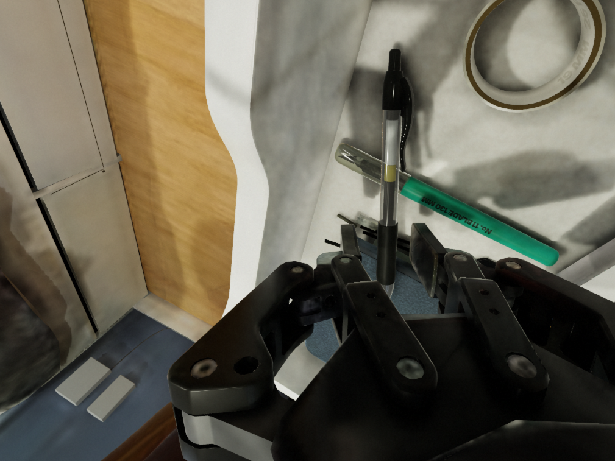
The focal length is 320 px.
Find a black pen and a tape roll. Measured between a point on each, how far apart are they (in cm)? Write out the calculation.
Black pen: pixel (386, 271), depth: about 18.2 cm
Tape roll: pixel (566, 86), depth: about 11.8 cm
Gap across the image: about 10.1 cm
Depth gap = 18.2 - 11.8 = 6.4 cm
Straight-line distance = sqrt(gap across the image^2 + depth gap^2) = sqrt(10.1^2 + 6.4^2) = 12.0 cm
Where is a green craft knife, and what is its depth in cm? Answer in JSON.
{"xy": [446, 204], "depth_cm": 17.4}
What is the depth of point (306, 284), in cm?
11.3
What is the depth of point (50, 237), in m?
1.00
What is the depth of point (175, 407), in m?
0.08
